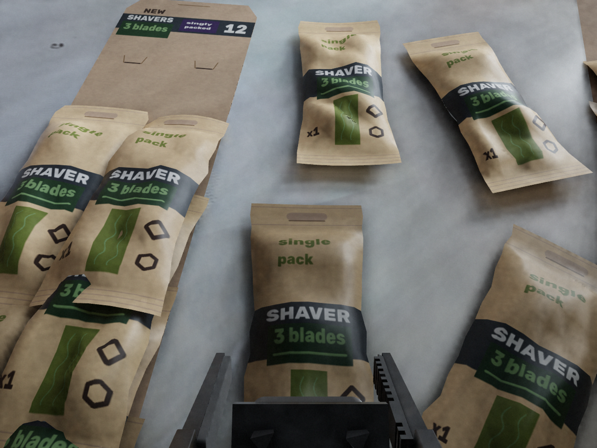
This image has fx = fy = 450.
Which is closer: the spot at pixel (142, 5), the loose brown pouch located at (319, 298)? The loose brown pouch located at (319, 298)
Could you estimate how far the spot at pixel (164, 147) is from the camera? 28 cm
closest to cam between the spot at pixel (584, 314) and the spot at pixel (312, 63)? The spot at pixel (584, 314)
